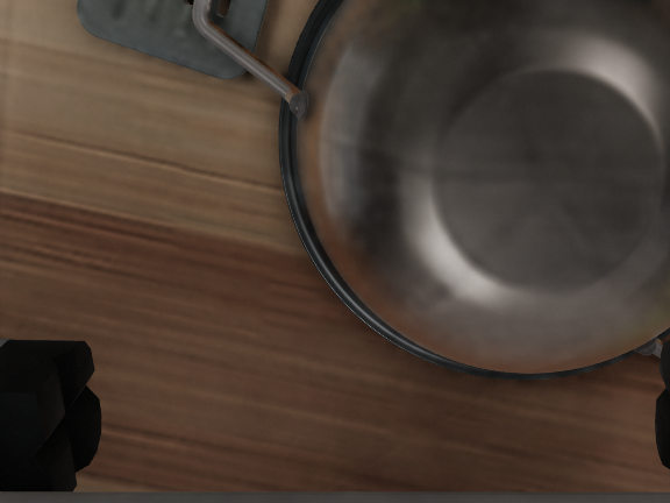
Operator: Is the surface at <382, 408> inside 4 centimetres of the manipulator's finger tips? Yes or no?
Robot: No.
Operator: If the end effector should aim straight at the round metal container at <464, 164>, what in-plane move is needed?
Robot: 1.3 centimetres right and 2.2 centimetres up.
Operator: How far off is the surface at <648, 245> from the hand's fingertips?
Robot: 5.6 centimetres.
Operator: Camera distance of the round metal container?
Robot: 15.5 centimetres.
